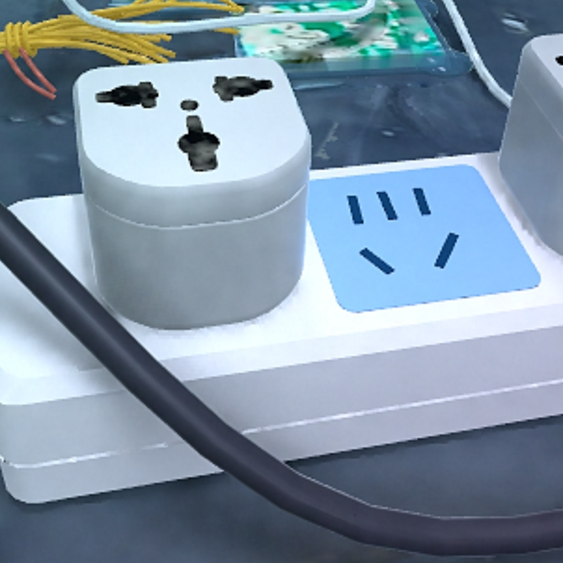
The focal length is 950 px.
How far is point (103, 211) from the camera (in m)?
0.14
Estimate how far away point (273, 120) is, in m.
0.15
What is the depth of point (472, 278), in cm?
17.0
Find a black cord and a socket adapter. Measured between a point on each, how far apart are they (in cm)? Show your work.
Black cord: pixel (535, 526), depth ≈ 15.4 cm
Socket adapter: pixel (153, 133), depth ≈ 14.7 cm
Gap in the image plane ≈ 8.7 cm
Depth gap = 15.4 - 14.7 = 0.7 cm
Distance = sqrt(gap in the image plane^2 + depth gap^2) = sqrt(8.7^2 + 0.7^2) = 8.7 cm
